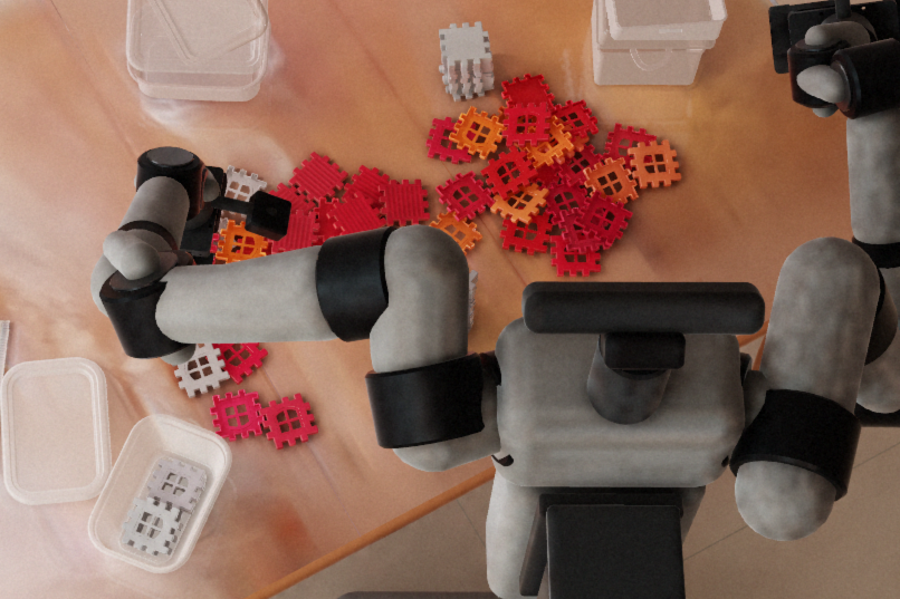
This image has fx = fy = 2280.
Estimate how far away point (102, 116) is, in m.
2.589
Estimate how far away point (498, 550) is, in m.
2.059
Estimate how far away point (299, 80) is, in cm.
260.9
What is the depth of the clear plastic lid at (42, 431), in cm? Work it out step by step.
Physical span: about 11.4 cm
Endpoints: (1, 434), (109, 427)
Apparent span = sqrt((109 - 1)^2 + (434 - 427)^2) = 108 px
Distance = focal length * physical span / apparent span = 2280 * 11.4 / 108 = 240.7 cm
